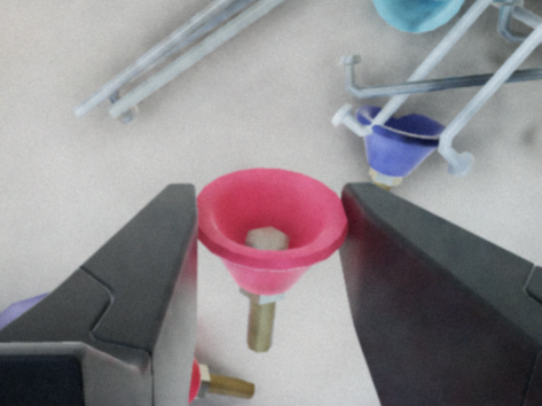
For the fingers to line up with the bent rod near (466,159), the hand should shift 1.9 inches to the right.
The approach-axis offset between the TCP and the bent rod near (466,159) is 1.5 inches.
